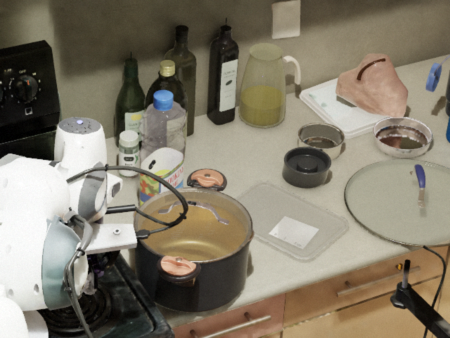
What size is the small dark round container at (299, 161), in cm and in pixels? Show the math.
Actual size ≈ 9.9 cm
Opposite edges: (283, 164), (328, 170)
Size in pixels = sqrt((328 - 283)^2 + (170 - 164)^2) = 45 px
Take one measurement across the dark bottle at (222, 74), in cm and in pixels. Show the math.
Actual size ≈ 6.7 cm
Opposite edges: (208, 73), (236, 75)
Size in pixels = sqrt((236 - 208)^2 + (75 - 73)^2) = 28 px
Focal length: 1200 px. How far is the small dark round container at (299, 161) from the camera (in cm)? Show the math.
Distance = focal length * actual size / size in pixels = 1200 * 9.9 / 45 = 264.0 cm
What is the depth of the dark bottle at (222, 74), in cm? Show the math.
Distance = focal length * actual size / size in pixels = 1200 * 6.7 / 28 = 287.1 cm
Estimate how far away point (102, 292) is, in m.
2.272
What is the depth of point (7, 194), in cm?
155.6
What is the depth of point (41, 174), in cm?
160.3
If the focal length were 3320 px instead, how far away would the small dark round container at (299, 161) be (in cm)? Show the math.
Distance = focal length * actual size / size in pixels = 3320 * 9.9 / 45 = 730.4 cm
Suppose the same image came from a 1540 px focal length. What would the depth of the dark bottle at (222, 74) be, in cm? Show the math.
Distance = focal length * actual size / size in pixels = 1540 * 6.7 / 28 = 368.5 cm
